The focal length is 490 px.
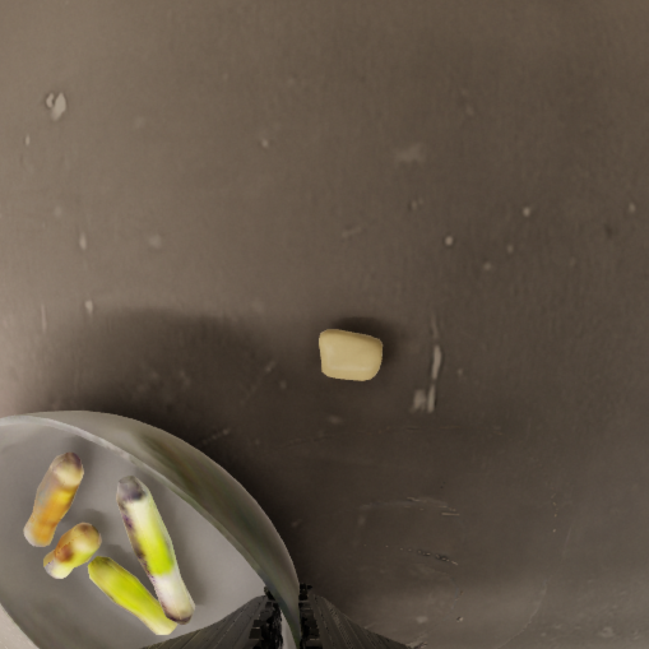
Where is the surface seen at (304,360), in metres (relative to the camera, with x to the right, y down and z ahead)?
(-0.004, 0.007, 0.092)

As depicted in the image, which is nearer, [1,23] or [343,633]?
[343,633]

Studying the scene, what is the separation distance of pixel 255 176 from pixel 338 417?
0.048 m

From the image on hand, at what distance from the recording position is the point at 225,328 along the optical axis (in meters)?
0.094

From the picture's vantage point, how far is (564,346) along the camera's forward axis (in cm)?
8.1

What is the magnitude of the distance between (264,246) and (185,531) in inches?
2.66

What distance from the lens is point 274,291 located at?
90mm

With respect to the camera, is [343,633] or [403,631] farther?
[403,631]

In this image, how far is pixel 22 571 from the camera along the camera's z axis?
4.23 inches

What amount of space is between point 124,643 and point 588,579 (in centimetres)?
12.4

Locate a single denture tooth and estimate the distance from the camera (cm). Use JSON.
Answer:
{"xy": [341, 355], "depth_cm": 8.5}

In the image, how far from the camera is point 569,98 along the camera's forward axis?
72mm

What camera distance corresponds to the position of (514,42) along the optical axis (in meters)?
0.071

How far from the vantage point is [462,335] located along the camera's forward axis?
0.279ft

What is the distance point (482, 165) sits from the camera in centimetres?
7.8

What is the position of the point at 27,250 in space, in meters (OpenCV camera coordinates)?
(-0.072, -0.017, 0.102)

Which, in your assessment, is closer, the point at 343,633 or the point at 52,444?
the point at 343,633

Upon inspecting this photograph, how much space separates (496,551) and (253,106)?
103 millimetres
